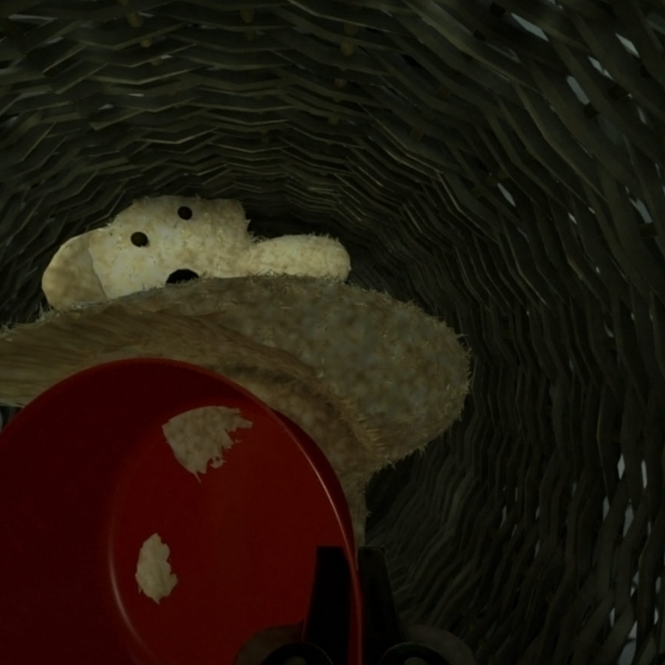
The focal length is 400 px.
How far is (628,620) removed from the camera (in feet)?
0.34

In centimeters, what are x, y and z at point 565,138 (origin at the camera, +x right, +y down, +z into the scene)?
(5.0, -4.1, 8.1)

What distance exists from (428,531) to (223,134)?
186 millimetres

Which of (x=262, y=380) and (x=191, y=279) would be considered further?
(x=262, y=380)

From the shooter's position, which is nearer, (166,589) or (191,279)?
(191,279)

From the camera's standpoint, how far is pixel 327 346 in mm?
94

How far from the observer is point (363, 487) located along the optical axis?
0.17 m

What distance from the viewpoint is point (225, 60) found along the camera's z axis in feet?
0.33

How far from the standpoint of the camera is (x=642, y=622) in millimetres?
99

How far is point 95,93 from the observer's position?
10.8 centimetres

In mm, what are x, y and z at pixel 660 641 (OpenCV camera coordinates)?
(76, 71, 94)

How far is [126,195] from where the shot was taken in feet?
0.52

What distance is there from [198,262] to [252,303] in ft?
0.25

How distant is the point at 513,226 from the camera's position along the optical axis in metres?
0.11

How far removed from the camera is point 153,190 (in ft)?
0.53

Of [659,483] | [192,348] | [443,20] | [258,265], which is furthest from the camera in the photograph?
[258,265]

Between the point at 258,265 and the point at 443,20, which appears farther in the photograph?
the point at 258,265

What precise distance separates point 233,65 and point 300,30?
0.434 ft

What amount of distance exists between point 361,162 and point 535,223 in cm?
6.3

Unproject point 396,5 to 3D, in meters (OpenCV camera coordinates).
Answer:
(0.013, -0.068, 0.078)

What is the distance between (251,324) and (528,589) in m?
0.12

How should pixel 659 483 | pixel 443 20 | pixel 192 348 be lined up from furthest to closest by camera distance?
pixel 192 348, pixel 659 483, pixel 443 20

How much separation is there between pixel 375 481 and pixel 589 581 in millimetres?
118
